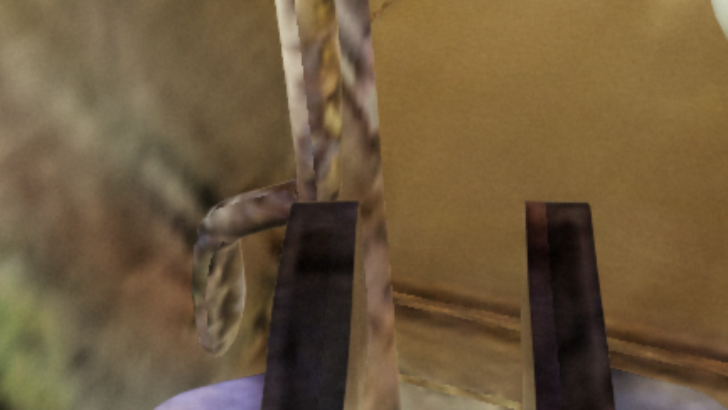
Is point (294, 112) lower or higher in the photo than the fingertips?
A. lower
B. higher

B

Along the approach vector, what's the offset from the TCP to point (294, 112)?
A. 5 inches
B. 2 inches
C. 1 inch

C

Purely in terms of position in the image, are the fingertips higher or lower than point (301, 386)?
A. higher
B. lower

A

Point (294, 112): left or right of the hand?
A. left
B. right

A

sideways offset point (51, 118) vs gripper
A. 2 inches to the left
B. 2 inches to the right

A

